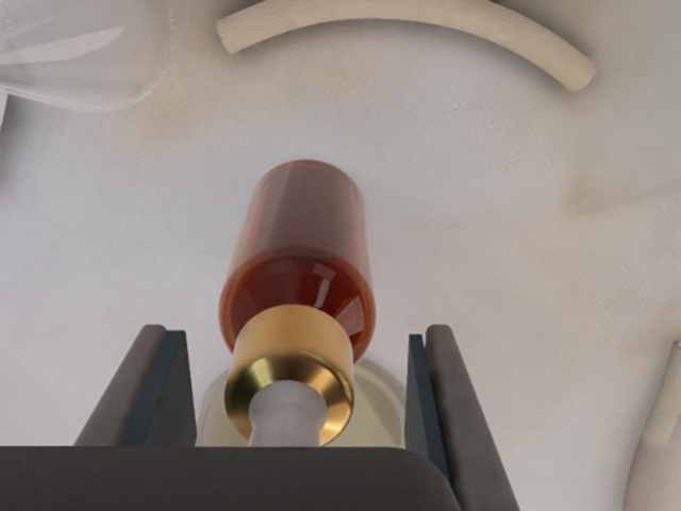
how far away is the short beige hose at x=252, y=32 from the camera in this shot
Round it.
Roughly 16 cm.
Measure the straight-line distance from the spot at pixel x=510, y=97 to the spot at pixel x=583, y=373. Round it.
The distance is about 9 cm.
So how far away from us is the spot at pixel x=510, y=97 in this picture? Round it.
Maybe 17 cm.
